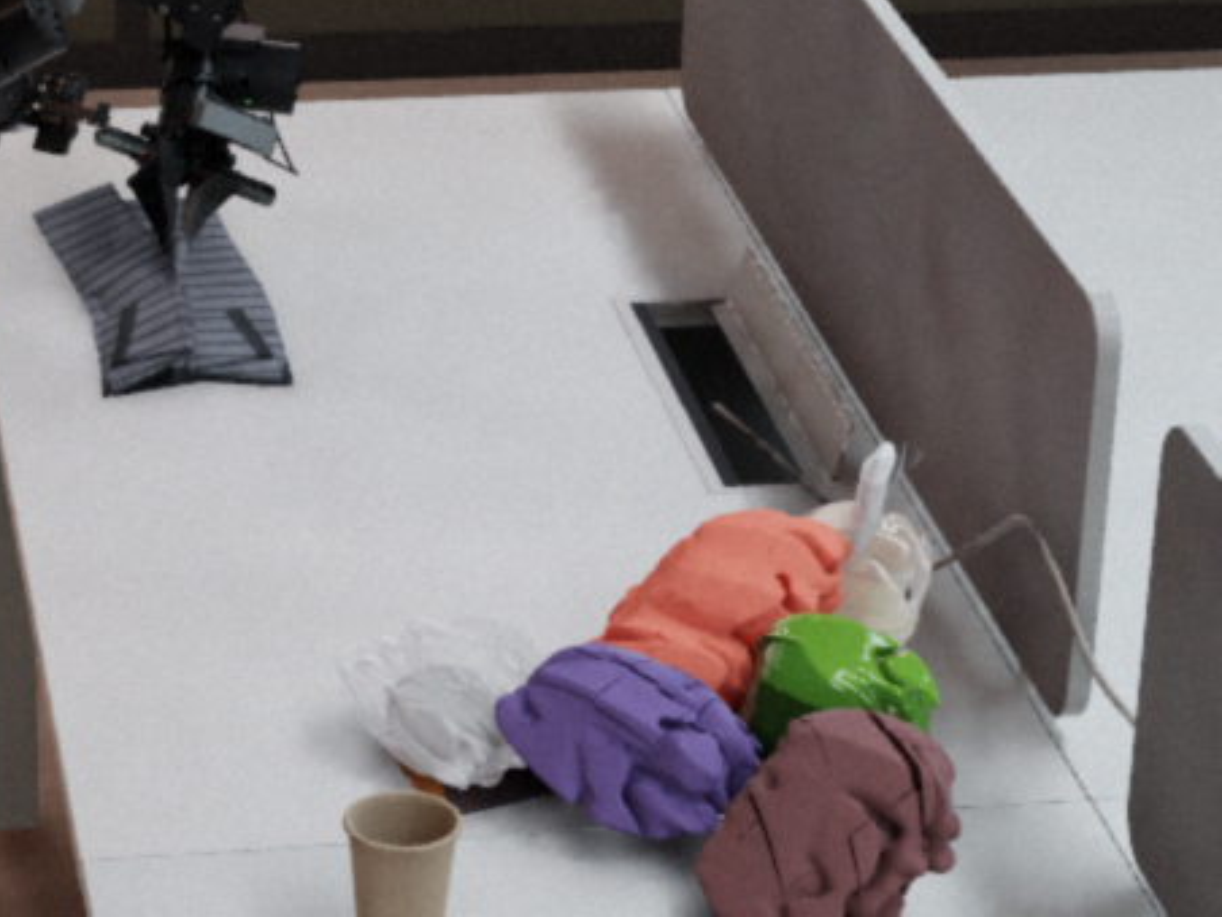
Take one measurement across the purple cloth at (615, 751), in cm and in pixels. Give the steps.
Actual span ≈ 11.6 cm
Opposite edges: (581, 803), (672, 666)
Apparent span = √((672 - 581)² + (803 - 666)²) = 164 px
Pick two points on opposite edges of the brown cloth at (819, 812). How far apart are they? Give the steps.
Actual span ≈ 15.3 cm
Opposite edges: (724, 812), (954, 812)
Apparent span = 954 - 724 = 230 px
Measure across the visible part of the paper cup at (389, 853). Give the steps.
Actual span ≈ 6.5 cm
Opposite edges: (351, 853), (453, 853)
Apparent span = 453 - 351 = 102 px
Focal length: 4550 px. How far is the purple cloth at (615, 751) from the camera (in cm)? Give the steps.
Distance = focal length · actual span / apparent span = 4550 · 11.6 / 164 = 321.8 cm
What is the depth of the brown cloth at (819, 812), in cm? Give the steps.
Distance = focal length · actual span / apparent span = 4550 · 15.3 / 230 = 302.7 cm
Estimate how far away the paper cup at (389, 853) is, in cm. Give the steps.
Distance = focal length · actual span / apparent span = 4550 · 6.5 / 102 = 290.0 cm
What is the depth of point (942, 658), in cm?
333.6
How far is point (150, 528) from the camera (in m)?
3.508
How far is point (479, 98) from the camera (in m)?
4.371
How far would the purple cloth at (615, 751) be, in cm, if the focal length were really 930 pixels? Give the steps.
Distance = focal length · actual span / apparent span = 930 · 11.6 / 164 = 65.8 cm
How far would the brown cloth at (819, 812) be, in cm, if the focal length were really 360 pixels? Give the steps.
Distance = focal length · actual span / apparent span = 360 · 15.3 / 230 = 23.9 cm
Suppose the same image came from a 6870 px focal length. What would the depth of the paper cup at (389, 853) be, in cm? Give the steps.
Distance = focal length · actual span / apparent span = 6870 · 6.5 / 102 = 437.8 cm
